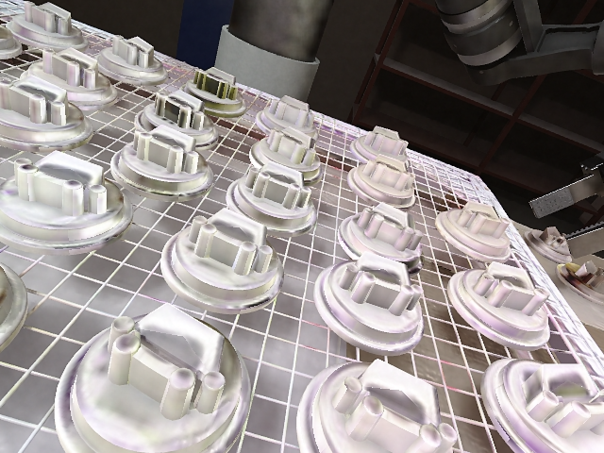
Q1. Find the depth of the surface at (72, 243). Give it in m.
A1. 0.180 metres

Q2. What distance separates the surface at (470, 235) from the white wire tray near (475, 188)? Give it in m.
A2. 0.148 metres

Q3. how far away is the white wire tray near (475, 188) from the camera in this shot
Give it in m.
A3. 0.427 metres

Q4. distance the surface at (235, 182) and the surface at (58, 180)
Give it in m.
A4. 0.117 metres

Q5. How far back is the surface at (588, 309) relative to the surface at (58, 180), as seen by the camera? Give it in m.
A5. 0.243 metres

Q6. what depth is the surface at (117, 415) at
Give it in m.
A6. 0.117 metres

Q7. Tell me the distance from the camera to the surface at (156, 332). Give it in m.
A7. 0.134 metres

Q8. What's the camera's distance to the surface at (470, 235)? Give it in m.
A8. 0.302 metres

